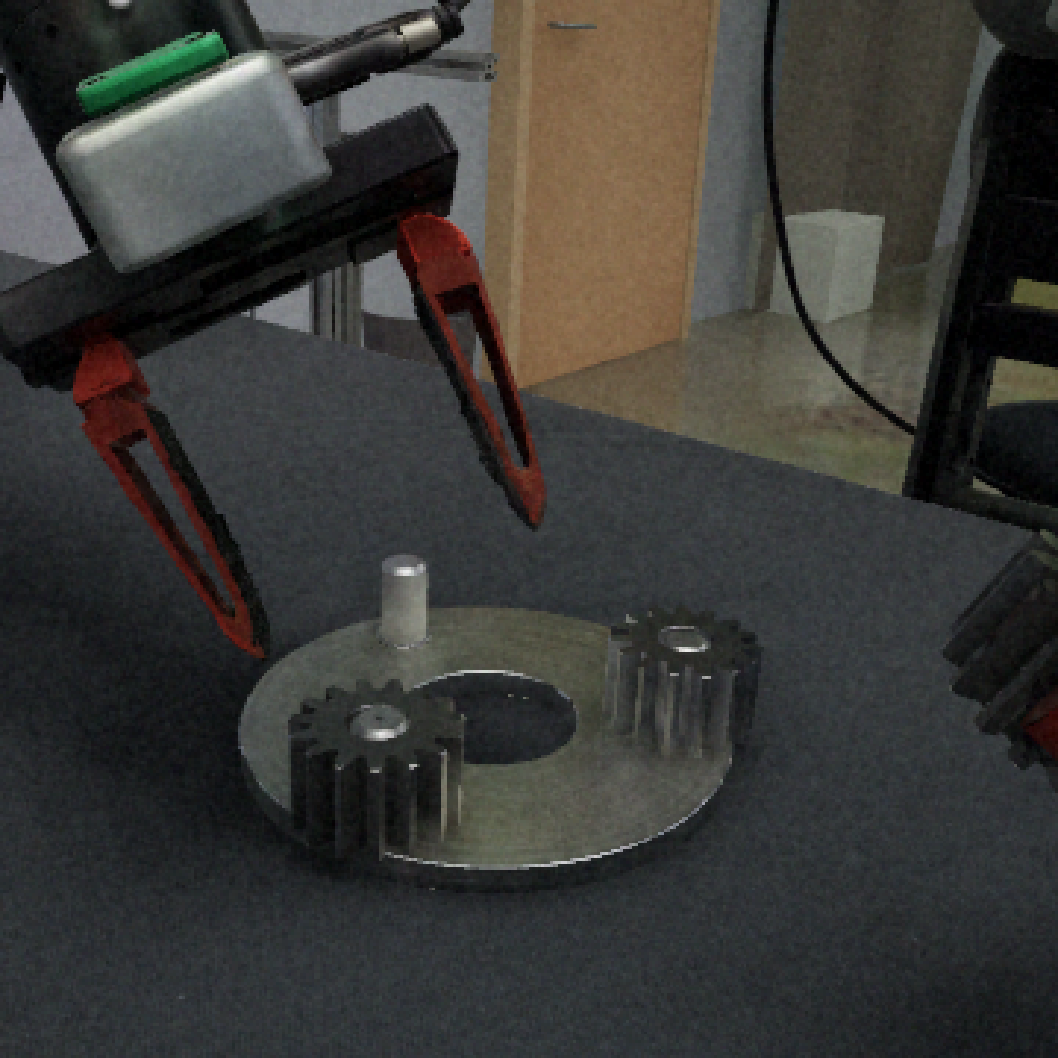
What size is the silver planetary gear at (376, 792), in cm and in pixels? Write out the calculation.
Actual size ≈ 4.4 cm
Opposite edges: (376, 687), (376, 861)
Size in pixels = 861 − 687 = 174 px
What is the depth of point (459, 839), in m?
0.313
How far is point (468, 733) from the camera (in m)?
0.372
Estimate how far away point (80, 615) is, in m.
0.427
